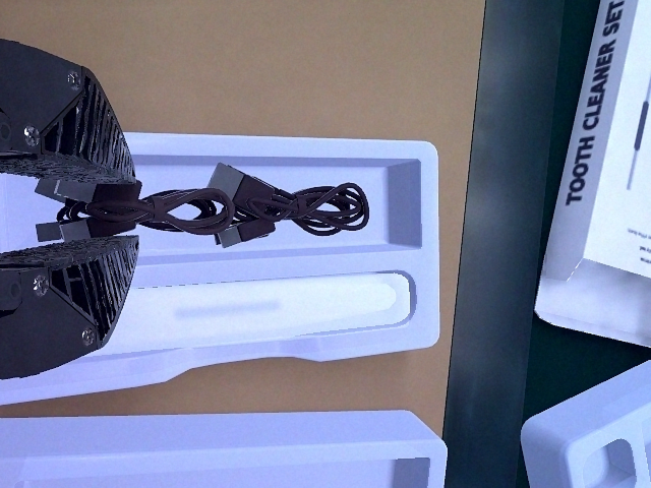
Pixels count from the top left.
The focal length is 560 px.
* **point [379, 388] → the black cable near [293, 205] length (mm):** 108
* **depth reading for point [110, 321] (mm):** 161
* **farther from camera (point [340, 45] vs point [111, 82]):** point [340, 45]
